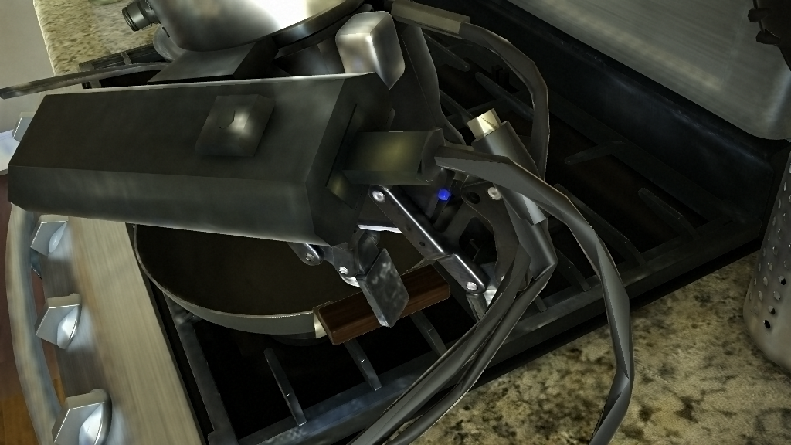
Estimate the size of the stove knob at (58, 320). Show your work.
Physical size ≈ 4.6 cm
Opposite edges: (49, 341), (72, 293)
Size in pixels = √((72 − 49)² + (341 − 293)²) = 53 px
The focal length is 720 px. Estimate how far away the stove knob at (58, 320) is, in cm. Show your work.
Depth = focal length × physical size ÷ size in pixels = 720 × 4.6 ÷ 53 = 62.5 cm
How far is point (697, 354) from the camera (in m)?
0.552
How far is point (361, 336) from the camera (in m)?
0.626
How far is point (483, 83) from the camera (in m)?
0.850
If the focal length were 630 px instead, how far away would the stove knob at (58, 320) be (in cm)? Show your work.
Depth = focal length × physical size ÷ size in pixels = 630 × 4.6 ÷ 53 = 54.7 cm
